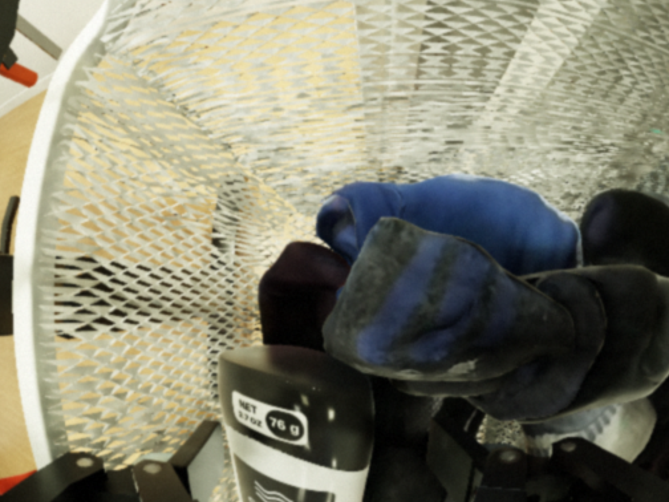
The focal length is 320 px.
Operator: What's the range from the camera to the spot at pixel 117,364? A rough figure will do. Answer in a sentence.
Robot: In camera coordinates, the spot at pixel 117,364 has a depth of 8 centimeters.
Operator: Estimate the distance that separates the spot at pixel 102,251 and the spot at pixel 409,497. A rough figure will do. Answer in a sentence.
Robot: A straight line from the spot at pixel 102,251 to the spot at pixel 409,497 would be 121 centimeters long.
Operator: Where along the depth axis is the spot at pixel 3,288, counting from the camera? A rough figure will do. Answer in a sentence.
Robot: The spot at pixel 3,288 appears at a camera distance of 19 centimeters.
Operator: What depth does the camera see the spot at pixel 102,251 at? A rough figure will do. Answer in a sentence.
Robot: From the viewpoint of this photo, the spot at pixel 102,251 is 95 centimeters away.
